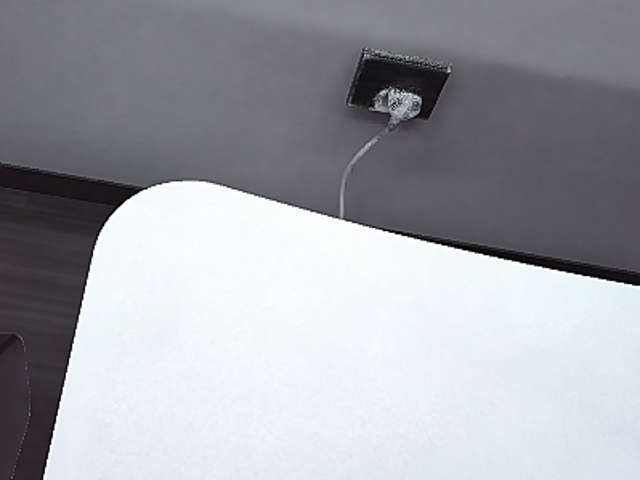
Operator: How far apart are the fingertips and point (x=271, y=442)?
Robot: Roughly 34.6 cm.
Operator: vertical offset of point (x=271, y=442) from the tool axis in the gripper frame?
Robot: 19.4 cm down.
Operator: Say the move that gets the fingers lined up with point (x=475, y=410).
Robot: 6.4 cm to the right, then 19.3 cm down.
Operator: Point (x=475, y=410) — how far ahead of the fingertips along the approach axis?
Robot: Roughly 31.0 cm.
